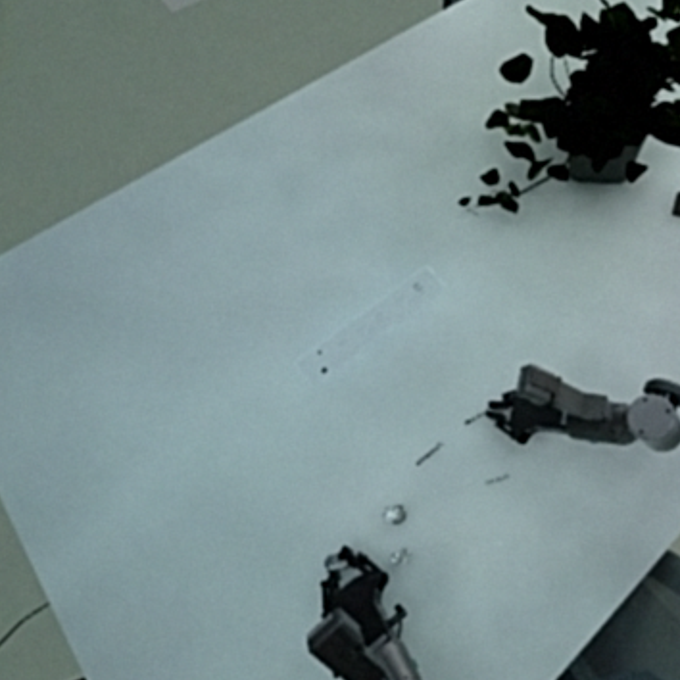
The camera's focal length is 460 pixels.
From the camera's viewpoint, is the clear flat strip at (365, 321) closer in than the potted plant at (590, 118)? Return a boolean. False
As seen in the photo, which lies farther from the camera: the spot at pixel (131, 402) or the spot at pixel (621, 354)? For the spot at pixel (131, 402) versus the spot at pixel (621, 354), the deeper object is the spot at pixel (131, 402).
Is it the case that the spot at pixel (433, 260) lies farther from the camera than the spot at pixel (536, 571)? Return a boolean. True
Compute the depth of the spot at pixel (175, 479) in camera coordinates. The spot at pixel (175, 479) has a depth from the camera of 85.3 cm.
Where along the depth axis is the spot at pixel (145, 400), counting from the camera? In camera coordinates, the spot at pixel (145, 400) has a depth of 92.3 cm.
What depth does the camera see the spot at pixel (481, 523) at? The range from the camera to the spot at pixel (481, 523) is 67.4 cm.
